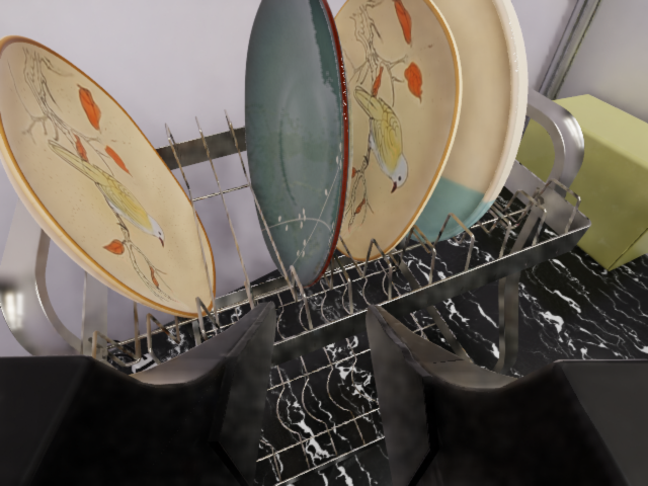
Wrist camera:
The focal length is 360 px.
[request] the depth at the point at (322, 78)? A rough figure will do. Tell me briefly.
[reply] 23 centimeters or so.
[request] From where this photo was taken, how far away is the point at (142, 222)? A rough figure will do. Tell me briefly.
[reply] Somewhere near 27 centimeters.
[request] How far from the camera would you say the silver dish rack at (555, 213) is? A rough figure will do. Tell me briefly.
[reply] 29 centimeters or so.
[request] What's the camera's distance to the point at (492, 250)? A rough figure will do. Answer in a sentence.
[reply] It's about 71 centimeters away.
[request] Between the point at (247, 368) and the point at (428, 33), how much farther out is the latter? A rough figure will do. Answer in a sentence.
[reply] The gap is 12 centimeters.
